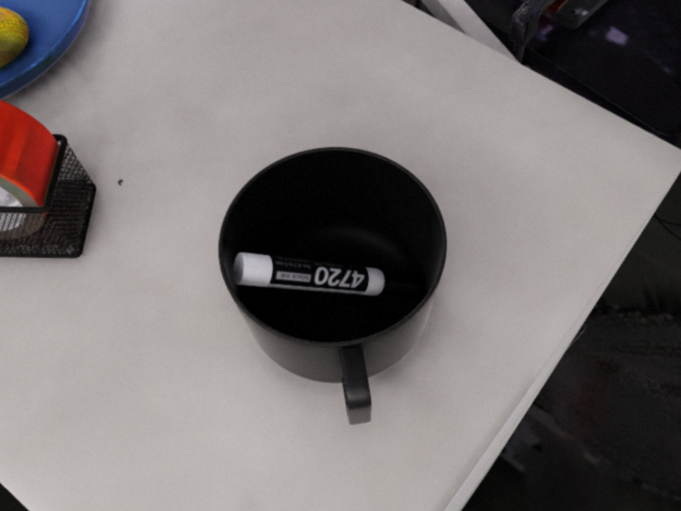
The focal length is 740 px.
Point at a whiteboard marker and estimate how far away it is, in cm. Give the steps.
Position in the image: (260, 277)
Edge pixels: (233, 267), (384, 281)
Size in pixels = √((384 − 233)² + (281 − 267)²) = 152 px
Physical size ≈ 9.4 cm
Depth = focal length × physical size / size in pixels = 740 × 9.4 / 152 = 45.8 cm
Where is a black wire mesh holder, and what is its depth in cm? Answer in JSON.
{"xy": [35, 211], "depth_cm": 45.6}
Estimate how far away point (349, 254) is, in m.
0.502
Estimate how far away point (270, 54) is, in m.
0.591
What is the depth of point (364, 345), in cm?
38.8
